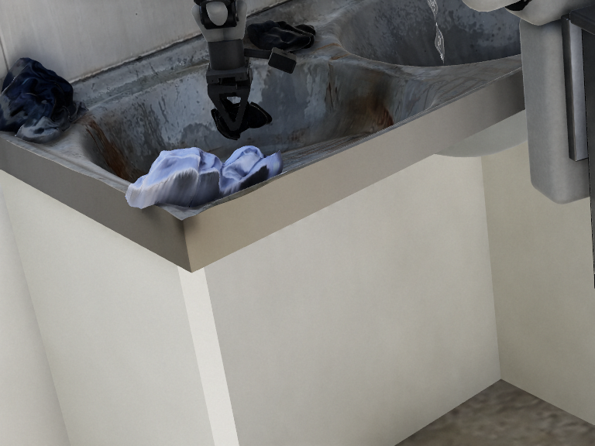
i need the depth for the lavender shirt located at column 179, row 169
[feet] Tell me briefly.
Estimated at 6.0ft.
the spot at pixel column 591, row 80 further from lens than the spot at pixel column 277, row 300
no
The spot at pixel column 365, row 18 and the spot at pixel column 332, row 171: which one is nearer to the camera? Tell me briefly.
Closer: the spot at pixel column 332, row 171
How far is the spot at pixel column 354, row 207 from where the picture was taken in feet? Tell me briefly.
That's 9.2ft.
distance camera the spot at pixel column 258, row 430
[feet] Tell me briefly.
About 9.2ft from the camera.
Depth reading at the spot at pixel column 505, row 171 in feet? Tell me briefly.
It's about 9.7ft away.
